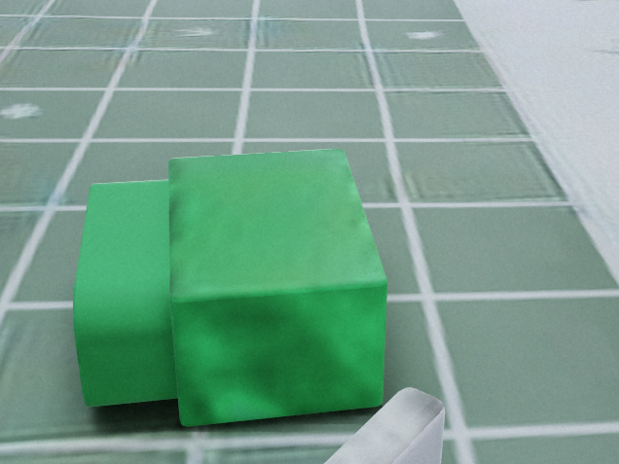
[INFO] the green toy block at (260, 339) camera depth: 17 cm
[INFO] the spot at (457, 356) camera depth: 20 cm
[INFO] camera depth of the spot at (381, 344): 18 cm
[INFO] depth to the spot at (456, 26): 42 cm
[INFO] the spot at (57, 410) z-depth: 19 cm
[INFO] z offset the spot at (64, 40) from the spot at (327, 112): 7 cm
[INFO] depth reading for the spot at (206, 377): 18 cm
